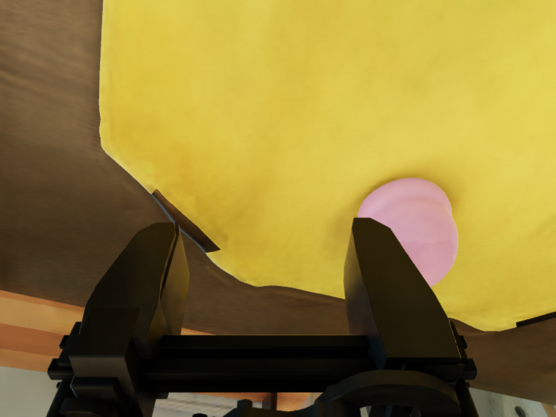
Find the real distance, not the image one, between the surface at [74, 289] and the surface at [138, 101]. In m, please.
0.136 m
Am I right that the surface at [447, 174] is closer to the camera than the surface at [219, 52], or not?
no
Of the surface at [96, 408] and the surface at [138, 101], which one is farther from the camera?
the surface at [138, 101]
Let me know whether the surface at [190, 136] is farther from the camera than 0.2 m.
no
